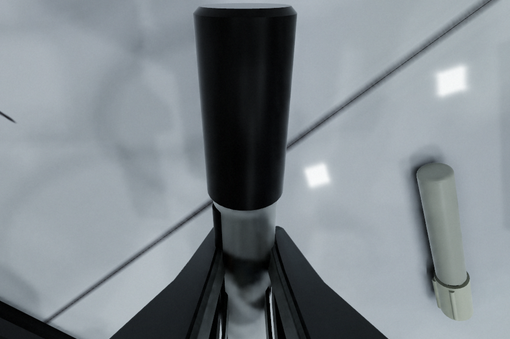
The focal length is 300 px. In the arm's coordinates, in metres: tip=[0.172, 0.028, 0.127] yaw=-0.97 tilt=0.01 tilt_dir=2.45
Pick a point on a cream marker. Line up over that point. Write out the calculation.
Cream marker: at (443, 213)
Spot straight below the gripper: (246, 147)
Gap right in the image ≈ 0.107 m
Gap up in the image ≈ -0.032 m
Image right, in the arm's axes = (cos(yaw), sin(yaw)) = (cos(-0.97), sin(-0.97)) = (0.565, -0.825)
Image up, in the arm's axes = (-sin(yaw), cos(yaw)) = (0.825, 0.565)
Move = gap right × image right + gap up × image up = 0.107 × (0.565, -0.825) + (-0.032) × (0.825, 0.565) = (0.034, -0.106) m
Target = tip + move = (0.172, 0.028) + (0.034, -0.106) = (0.206, -0.078) m
Length of the move = √(0.034² + (-0.106)²) = 0.111 m
Lined up already (within 0.02 m)? 0.111 ≥ 0.02, so no
